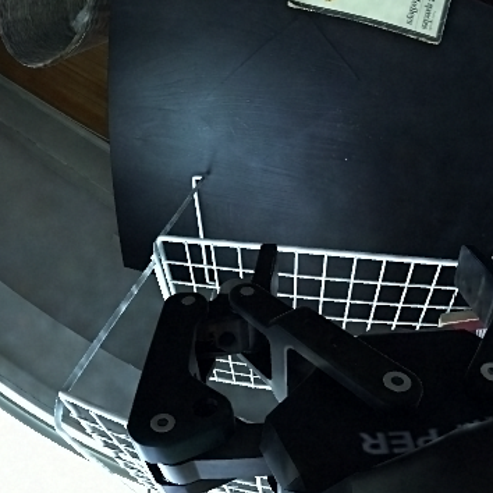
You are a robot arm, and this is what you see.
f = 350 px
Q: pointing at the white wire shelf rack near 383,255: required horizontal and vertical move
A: 4.5 cm right and 6.6 cm down.
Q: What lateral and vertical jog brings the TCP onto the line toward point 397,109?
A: Needs 9.1 cm right and 5.7 cm up to point at point 397,109.
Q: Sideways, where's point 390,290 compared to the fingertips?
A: I'd say 12.5 cm right.
